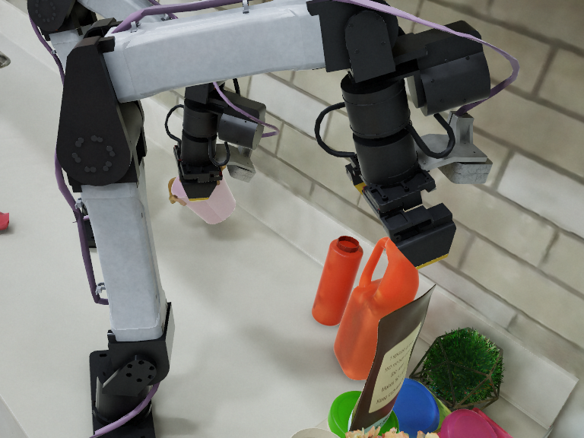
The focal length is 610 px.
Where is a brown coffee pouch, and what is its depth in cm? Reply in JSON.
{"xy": [391, 347], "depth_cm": 64.3}
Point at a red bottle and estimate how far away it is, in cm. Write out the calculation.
Position in the image: (338, 280)
Endpoints: (323, 324), (350, 236)
Span in pixels = sqrt((350 - 323)**2 + (324 - 236)**2) = 92 px
Real span ~ 15.2 cm
Distance = focal length * real span / span in pixels = 610 * 15.2 / 92 = 100.8 cm
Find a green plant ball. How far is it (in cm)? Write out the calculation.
Position in the image: (470, 365)
Endpoints: (432, 344), (498, 395)
Span in pixels = sqrt((498 - 432)**2 + (395 - 344)**2) = 83 px
Real span ~ 12.3 cm
Distance = focal length * real span / span in pixels = 610 * 12.3 / 83 = 90.4 cm
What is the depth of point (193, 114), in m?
0.949
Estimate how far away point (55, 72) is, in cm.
169.8
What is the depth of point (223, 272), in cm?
106.6
